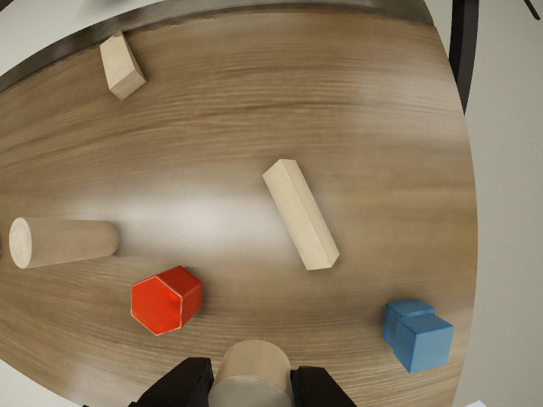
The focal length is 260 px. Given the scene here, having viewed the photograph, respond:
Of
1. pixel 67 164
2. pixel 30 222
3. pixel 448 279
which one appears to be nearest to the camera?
pixel 30 222

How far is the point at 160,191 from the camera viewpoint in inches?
7.36

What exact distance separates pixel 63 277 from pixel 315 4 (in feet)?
1.180

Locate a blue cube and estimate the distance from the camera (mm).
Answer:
[421, 339], 116 mm

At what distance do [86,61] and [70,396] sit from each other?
15.21 inches

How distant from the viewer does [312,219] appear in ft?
0.532

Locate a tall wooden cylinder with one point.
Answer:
(57, 240)

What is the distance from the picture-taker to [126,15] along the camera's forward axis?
205 mm

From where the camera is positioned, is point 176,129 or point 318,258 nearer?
point 318,258

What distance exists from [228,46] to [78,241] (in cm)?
19.4

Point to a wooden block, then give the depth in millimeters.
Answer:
(123, 86), 183 millimeters

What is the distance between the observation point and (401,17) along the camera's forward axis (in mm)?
193

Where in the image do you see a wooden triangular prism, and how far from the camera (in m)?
[306, 229], 0.163 m

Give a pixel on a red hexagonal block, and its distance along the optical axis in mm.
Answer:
(170, 295), 141 mm

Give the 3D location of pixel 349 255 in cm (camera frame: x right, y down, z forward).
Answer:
(5.6, 3.8, 17.8)

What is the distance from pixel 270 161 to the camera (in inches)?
7.29

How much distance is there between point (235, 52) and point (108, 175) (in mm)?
151

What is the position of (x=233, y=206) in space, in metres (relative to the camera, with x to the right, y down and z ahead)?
(-0.027, 0.002, 0.184)

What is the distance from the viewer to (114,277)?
7.22 inches

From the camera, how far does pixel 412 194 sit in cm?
17.9

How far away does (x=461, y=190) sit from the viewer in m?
0.177

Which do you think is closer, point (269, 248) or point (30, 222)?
point (30, 222)
